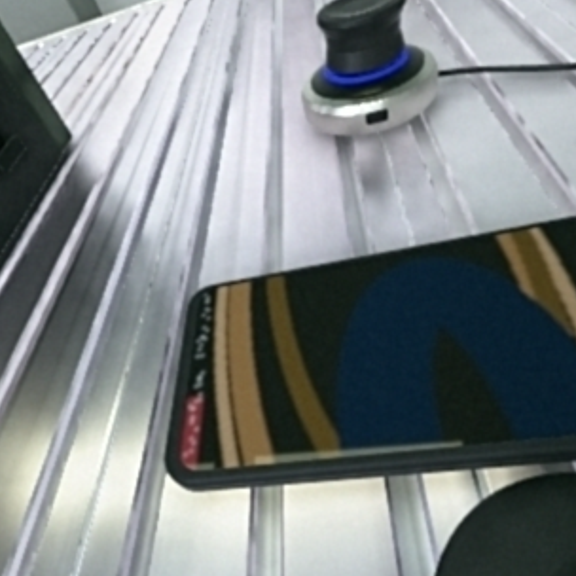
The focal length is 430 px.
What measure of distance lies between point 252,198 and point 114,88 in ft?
0.923

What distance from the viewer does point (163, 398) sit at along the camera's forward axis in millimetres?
168

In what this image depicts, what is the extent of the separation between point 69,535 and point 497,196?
0.207 m

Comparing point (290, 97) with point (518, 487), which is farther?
point (290, 97)

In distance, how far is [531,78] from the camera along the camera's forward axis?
0.249 m

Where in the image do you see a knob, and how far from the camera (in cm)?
[372, 76], 24.2 cm

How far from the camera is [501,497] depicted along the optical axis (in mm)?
112

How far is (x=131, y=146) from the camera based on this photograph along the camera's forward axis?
0.314m

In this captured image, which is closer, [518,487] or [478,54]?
[518,487]

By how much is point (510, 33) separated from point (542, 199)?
0.165 m

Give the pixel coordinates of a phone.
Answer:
(351, 378)

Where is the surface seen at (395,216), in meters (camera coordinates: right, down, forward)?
(0.045, -0.031, 0.199)

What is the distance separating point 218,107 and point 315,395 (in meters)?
0.261

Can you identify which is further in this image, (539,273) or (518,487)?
(539,273)

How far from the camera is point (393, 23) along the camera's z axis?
231mm

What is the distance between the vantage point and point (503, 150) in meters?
0.213

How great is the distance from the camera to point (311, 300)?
0.164 metres

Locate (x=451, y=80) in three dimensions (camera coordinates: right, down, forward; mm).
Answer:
(93, -121, 268)

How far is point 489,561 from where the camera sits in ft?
0.330
